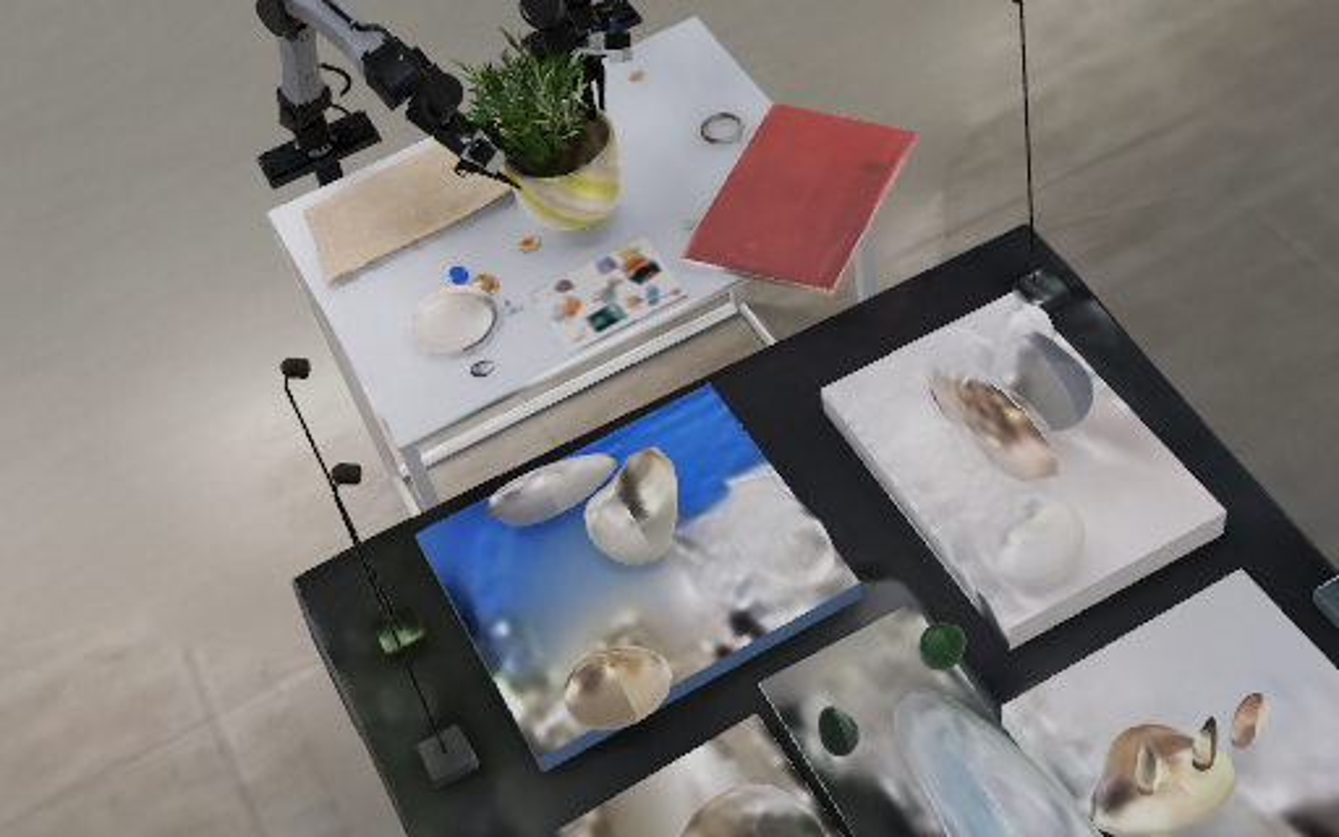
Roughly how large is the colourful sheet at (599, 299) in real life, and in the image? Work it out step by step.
Physical size ≈ 21.0 cm
Endpoints: (549, 324), (666, 266)
Size in the image = √((666 − 549)² + (324 − 266)²) = 131 px
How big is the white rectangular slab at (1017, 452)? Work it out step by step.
Physical size ≈ 44.6 cm
Endpoints: (926, 334), (1122, 588)
Size in the image = √((1122 − 926)² + (588 − 334)²) = 321 px
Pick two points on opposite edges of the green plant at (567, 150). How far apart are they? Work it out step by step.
Physical size ≈ 31.3 cm
Endpoints: (504, 50), (608, 216)
Size in the image = √((608 − 504)² + (216 − 50)²) = 196 px
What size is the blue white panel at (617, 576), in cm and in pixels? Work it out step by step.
Physical size ≈ 48.6 cm
Endpoints: (478, 654), (785, 484)
Size in the image = √((785 − 478)² + (654 − 484)²) = 351 px
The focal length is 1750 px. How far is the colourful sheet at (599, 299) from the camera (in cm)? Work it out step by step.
Distance = focal length × physical size / size in the image = 1750 × 21.0 / 131 = 280.5 cm
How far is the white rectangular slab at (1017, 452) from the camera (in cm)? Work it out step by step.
Distance = focal length × physical size / size in the image = 1750 × 44.6 / 321 = 243.1 cm
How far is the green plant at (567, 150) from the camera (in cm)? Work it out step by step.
Distance = focal length × physical size / size in the image = 1750 × 31.3 / 196 = 279.5 cm
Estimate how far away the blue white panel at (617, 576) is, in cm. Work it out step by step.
Distance = focal length × physical size / size in the image = 1750 × 48.6 / 351 = 242.3 cm
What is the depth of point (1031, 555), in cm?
223.1
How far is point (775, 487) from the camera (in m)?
2.452
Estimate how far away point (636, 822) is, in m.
2.186
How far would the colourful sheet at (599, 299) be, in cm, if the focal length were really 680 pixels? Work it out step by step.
Distance = focal length × physical size / size in the image = 680 × 21.0 / 131 = 109.0 cm
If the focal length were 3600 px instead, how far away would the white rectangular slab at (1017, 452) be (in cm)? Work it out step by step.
Distance = focal length × physical size / size in the image = 3600 × 44.6 / 321 = 500.2 cm
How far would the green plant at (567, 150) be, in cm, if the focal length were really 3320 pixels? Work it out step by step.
Distance = focal length × physical size / size in the image = 3320 × 31.3 / 196 = 530.2 cm
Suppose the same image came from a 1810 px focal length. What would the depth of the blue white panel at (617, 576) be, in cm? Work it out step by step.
Distance = focal length × physical size / size in the image = 1810 × 48.6 / 351 = 250.6 cm
